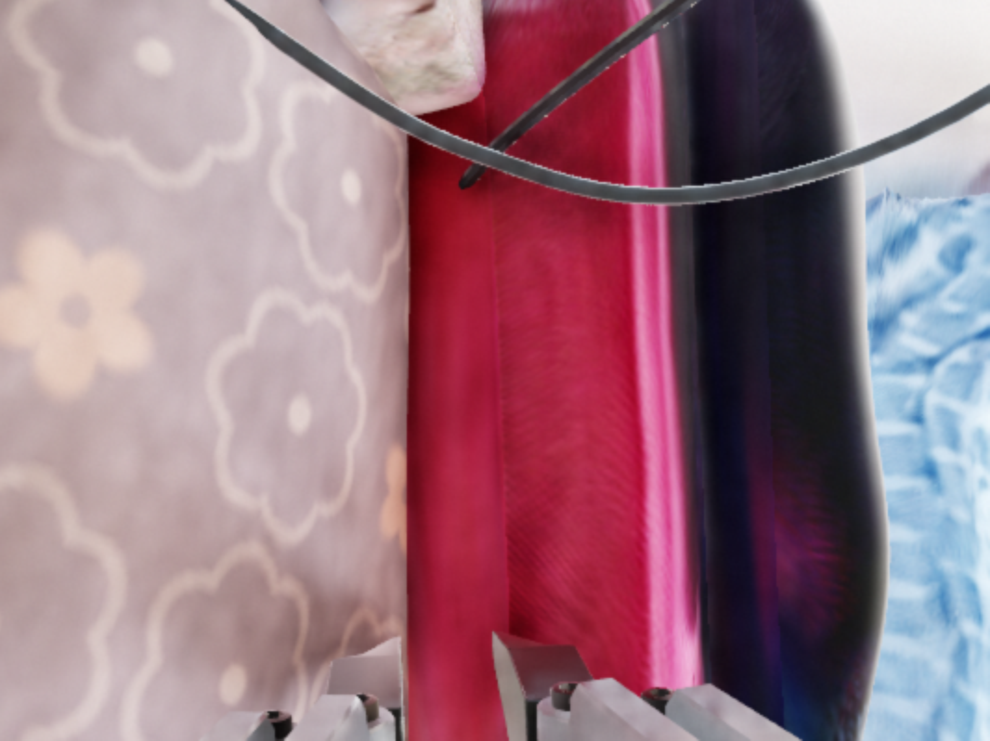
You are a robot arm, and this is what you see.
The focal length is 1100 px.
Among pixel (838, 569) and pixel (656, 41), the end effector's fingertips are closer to pixel (838, 569).
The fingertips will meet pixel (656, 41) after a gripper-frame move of 0.05 m to the right, 0.13 m up and 0.02 m forward.
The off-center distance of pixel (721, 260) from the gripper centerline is 0.07 m to the right.
